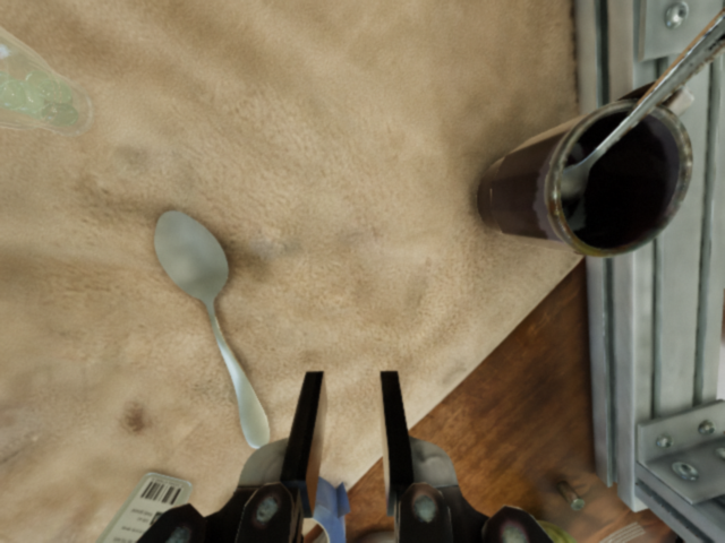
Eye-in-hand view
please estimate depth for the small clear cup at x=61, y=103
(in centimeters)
approximately 15.8 cm
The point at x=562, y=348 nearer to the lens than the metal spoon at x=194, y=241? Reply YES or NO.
NO
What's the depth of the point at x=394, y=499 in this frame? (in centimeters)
approximately 7.6 cm
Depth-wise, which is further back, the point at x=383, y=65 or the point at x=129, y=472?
the point at x=129, y=472
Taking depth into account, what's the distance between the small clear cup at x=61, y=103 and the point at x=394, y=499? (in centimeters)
approximately 25.4 cm
